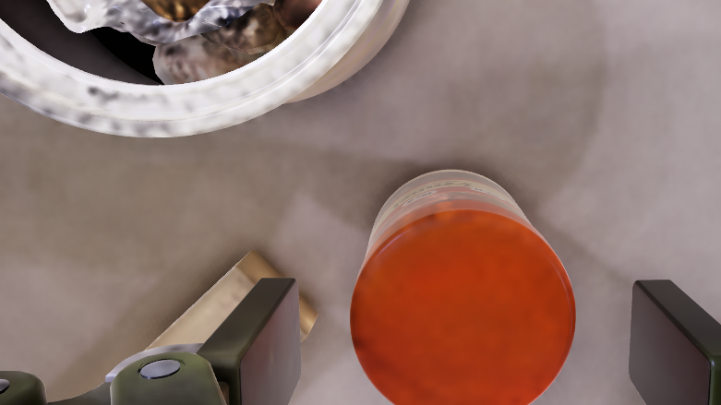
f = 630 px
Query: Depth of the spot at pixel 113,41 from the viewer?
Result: 0.146 metres
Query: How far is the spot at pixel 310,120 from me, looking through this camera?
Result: 0.165 metres
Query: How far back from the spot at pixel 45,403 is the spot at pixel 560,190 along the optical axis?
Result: 0.078 metres
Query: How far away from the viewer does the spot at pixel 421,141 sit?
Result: 0.163 metres
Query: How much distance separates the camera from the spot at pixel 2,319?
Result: 0.187 metres
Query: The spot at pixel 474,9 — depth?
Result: 0.154 metres
